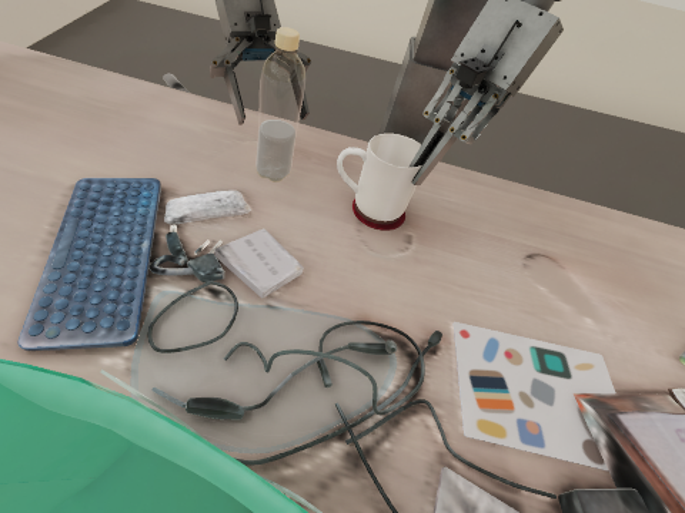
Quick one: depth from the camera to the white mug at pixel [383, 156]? 24.2 inches.
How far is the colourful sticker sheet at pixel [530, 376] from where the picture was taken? 19.8 inches.
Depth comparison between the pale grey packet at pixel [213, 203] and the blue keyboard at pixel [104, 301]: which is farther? The pale grey packet.
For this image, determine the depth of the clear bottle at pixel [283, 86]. 20.0 inches.
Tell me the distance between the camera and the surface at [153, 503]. 12.8 inches.
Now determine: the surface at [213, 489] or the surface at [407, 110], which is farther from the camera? The surface at [407, 110].
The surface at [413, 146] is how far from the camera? 23.4 inches.
